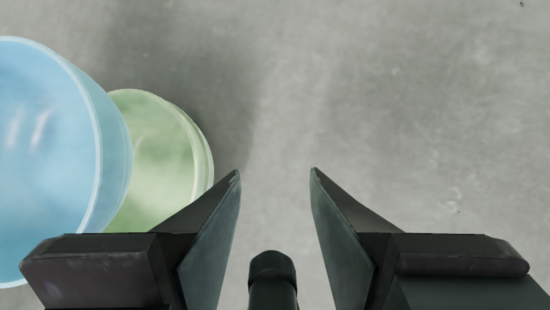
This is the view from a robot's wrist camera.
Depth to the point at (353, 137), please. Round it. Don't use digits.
Twenty-six centimetres.
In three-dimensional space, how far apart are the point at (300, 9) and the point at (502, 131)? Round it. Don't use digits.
Twenty-two centimetres.
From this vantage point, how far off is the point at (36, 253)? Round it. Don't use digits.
Six centimetres.
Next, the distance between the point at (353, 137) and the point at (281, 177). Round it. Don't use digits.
Eight centimetres.
